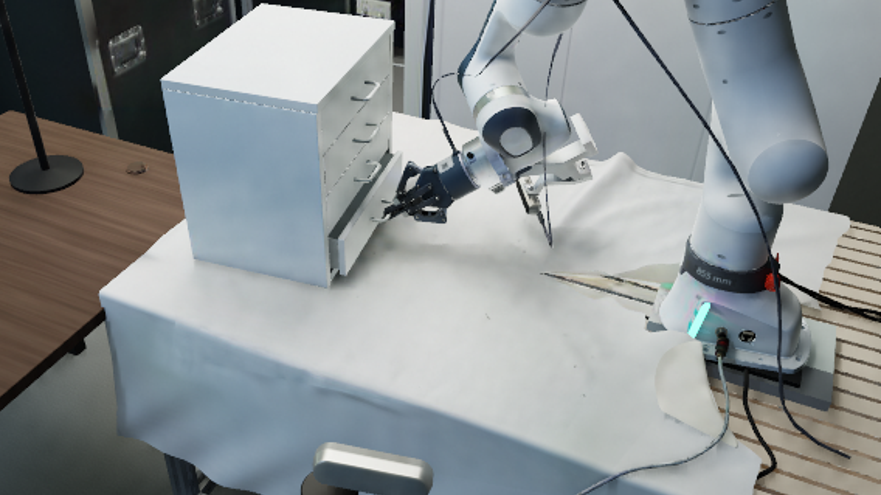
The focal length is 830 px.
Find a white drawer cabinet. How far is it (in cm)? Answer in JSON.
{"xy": [266, 155], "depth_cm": 128.5}
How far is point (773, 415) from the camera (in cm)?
118.6
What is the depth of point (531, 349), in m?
1.291
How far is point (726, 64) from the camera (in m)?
1.011
